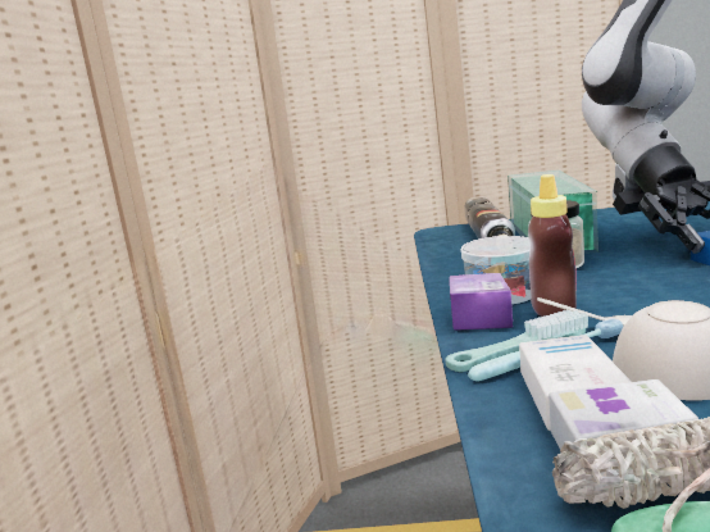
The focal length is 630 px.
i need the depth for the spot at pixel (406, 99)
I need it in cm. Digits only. 149.9
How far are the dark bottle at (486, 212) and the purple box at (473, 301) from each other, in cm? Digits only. 40.3
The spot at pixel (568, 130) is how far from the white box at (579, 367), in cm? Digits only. 121.2
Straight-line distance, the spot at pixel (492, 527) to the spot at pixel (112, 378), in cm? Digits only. 69.2
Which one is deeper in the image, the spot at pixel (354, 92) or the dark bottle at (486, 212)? spot at pixel (354, 92)
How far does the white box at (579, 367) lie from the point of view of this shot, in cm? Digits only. 52.9
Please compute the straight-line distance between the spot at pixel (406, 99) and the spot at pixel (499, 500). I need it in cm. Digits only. 120.9
